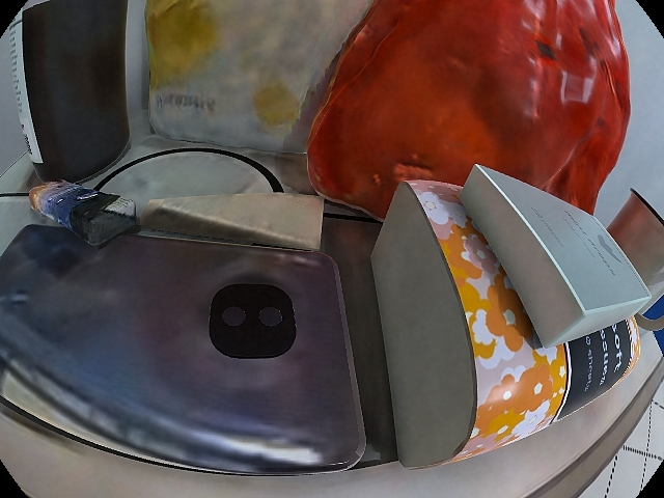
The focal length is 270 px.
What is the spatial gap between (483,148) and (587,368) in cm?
10.2

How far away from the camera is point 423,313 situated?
7.0 centimetres

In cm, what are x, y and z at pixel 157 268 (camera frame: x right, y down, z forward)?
(-6.1, 0.7, 8.0)

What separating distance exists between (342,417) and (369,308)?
0.051 m

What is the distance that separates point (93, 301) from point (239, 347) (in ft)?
0.174

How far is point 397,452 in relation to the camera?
0.216 ft

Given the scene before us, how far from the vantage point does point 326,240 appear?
0.423 feet

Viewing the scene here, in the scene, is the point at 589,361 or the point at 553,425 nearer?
the point at 589,361

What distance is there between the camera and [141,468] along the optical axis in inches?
1.67

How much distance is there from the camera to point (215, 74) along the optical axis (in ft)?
0.429

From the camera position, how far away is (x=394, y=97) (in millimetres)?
112

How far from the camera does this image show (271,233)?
0.386ft

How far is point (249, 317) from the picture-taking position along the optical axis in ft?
0.248

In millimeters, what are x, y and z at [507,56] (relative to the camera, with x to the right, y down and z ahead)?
(84, -92, 87)

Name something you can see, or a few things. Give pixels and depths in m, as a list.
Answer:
- lighter [84, 210]: 0.072 m
- paper slip [285, 228]: 0.122 m
- small pale box [548, 256]: 0.046 m
- smartphone [133, 375]: 0.053 m
- tissue pack [487, 356]: 0.046 m

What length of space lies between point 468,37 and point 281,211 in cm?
13.2

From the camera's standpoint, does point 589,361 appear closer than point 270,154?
Yes

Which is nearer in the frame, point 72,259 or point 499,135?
point 72,259
